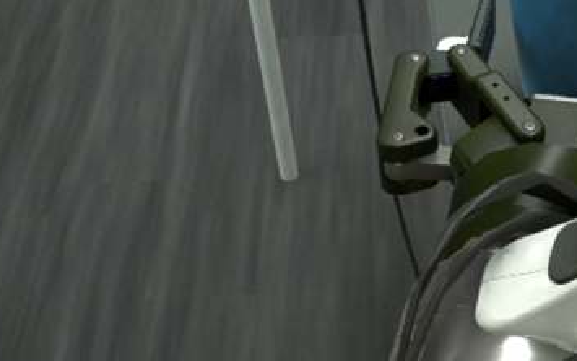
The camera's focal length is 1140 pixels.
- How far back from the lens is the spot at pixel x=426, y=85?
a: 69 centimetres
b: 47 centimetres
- b
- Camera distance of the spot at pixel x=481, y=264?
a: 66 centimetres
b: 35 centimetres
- b
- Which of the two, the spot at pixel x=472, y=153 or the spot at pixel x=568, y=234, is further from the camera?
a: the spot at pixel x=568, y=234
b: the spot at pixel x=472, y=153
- b
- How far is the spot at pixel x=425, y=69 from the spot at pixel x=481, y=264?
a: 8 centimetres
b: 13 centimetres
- b
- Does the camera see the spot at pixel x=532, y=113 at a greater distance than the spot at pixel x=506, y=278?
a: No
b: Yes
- b
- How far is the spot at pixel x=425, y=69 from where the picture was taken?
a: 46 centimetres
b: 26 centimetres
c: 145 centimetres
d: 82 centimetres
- a
